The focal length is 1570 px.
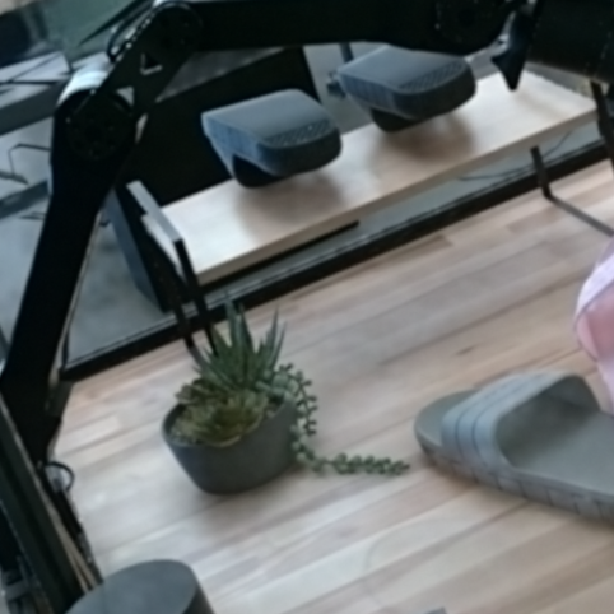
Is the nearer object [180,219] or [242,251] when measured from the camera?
[242,251]

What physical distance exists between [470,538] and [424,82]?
0.451 metres

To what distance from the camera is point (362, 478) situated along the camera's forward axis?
1.243 metres

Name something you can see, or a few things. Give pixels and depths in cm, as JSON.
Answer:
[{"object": "potted plant", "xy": [217, 417], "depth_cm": 124.9}, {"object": "wooden shelf", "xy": [254, 222], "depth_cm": 140.5}, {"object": "black slide", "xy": [291, 120], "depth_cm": 140.3}]

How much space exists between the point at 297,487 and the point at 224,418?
83mm

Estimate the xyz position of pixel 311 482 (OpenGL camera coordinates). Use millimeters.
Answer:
(4, -141, -1262)

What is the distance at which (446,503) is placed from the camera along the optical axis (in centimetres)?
117.1

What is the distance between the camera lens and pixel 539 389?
115.0cm

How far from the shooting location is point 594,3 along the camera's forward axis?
1.010 metres

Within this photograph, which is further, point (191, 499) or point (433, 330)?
point (433, 330)

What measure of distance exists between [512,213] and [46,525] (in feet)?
3.006

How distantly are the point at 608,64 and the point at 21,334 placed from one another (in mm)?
449

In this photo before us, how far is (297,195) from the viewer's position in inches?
56.43

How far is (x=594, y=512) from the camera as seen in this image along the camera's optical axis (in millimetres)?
1085

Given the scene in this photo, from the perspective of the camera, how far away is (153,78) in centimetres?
102.7

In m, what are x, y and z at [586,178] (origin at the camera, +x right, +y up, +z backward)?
(0.293, 0.134, -1.650)

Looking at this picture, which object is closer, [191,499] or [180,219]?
[191,499]

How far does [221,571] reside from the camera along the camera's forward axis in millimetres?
1184
